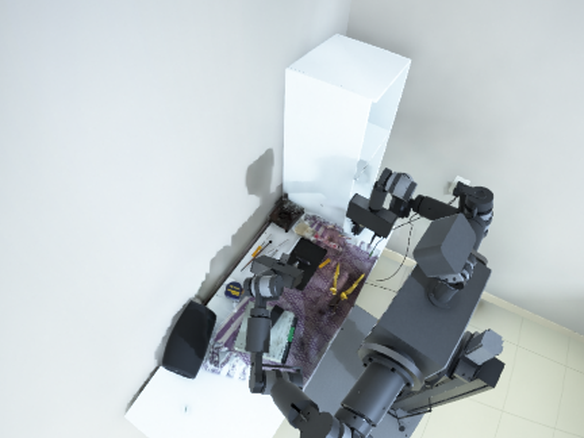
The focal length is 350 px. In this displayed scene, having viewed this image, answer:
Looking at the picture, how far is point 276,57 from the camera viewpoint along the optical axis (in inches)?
35.89

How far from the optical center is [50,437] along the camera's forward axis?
0.660 meters

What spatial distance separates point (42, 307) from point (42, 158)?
300 millimetres

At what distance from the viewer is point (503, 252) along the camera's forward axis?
1.637 metres

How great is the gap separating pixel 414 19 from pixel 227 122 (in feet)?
2.540

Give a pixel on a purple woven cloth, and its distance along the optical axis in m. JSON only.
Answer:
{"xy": [311, 319], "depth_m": 1.195}

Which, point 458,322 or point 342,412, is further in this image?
point 458,322

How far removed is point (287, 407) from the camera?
0.681 metres

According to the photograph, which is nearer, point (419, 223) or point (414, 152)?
point (414, 152)

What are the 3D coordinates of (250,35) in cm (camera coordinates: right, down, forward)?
(-10.5, -44.2, 76.4)

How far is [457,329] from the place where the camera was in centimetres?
66.1

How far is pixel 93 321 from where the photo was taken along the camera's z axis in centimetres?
71.5

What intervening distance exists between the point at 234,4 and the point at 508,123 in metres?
1.089

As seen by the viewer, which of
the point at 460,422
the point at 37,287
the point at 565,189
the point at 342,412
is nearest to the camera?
the point at 37,287

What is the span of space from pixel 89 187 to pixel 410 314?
26.70 inches

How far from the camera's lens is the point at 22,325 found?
511mm

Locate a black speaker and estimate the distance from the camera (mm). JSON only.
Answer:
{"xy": [183, 341], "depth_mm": 1005}

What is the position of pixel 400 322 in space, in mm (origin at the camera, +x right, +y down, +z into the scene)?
(222, 213, 672)

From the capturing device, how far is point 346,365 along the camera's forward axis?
1.466 meters
